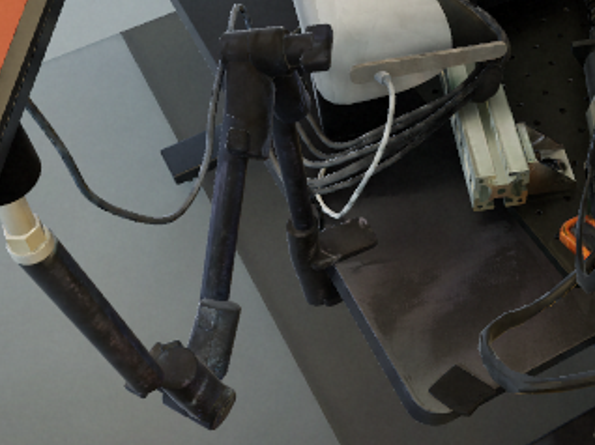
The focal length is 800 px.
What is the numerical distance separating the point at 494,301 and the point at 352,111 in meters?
0.194

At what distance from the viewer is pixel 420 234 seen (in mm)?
608

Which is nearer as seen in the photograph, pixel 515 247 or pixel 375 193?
pixel 515 247

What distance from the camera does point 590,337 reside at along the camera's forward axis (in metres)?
0.534

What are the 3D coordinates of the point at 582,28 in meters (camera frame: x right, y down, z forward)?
(0.255, -0.174, 0.697)

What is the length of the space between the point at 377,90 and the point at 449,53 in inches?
2.43

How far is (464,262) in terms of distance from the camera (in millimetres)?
586

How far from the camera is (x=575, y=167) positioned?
1.995ft

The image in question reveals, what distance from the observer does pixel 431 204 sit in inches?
24.54

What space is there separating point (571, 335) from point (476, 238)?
0.342 feet

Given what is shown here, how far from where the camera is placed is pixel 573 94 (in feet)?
2.143

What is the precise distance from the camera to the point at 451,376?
1.748 ft

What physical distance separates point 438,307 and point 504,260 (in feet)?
0.205

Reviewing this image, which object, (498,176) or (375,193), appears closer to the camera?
(498,176)

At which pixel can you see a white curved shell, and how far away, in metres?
(377, 25), 0.547 metres

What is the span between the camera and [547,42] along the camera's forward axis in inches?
27.34

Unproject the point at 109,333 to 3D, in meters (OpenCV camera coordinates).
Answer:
(-0.077, 0.046, 0.345)
